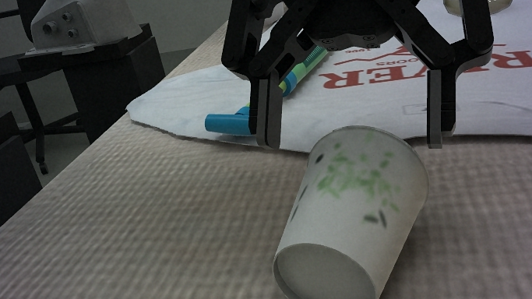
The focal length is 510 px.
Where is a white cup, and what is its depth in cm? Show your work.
Position in the image: (346, 210)
Opposite edges: (296, 197), (401, 248)
Size in the image = sqrt((401 - 296)^2 + (248 - 197)^2) = 117 px
Actual size: about 5.7 cm
Depth = focal length * actual size / size in the image = 510 * 5.7 / 117 = 24.8 cm
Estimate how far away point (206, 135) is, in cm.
48.2
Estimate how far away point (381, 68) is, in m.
0.57
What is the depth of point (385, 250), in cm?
23.3
